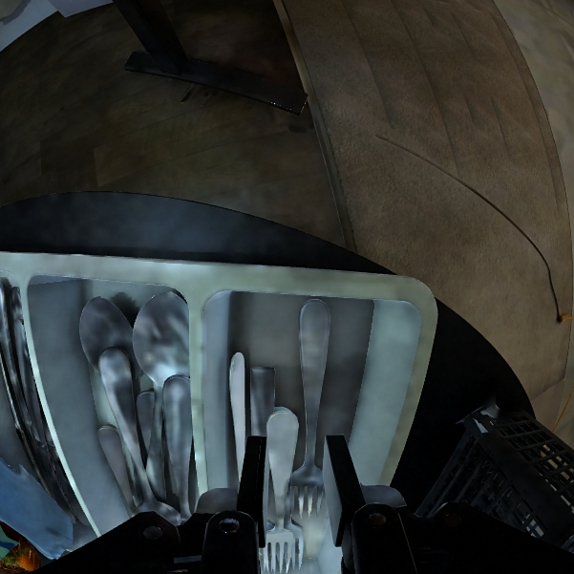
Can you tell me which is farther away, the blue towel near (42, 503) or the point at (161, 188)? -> The point at (161, 188).
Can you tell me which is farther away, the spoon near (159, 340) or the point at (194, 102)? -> The point at (194, 102).
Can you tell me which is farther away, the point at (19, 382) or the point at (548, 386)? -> The point at (548, 386).
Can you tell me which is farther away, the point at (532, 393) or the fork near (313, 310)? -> The point at (532, 393).
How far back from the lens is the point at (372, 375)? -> 5.9 inches.
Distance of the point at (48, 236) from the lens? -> 5.5 inches.
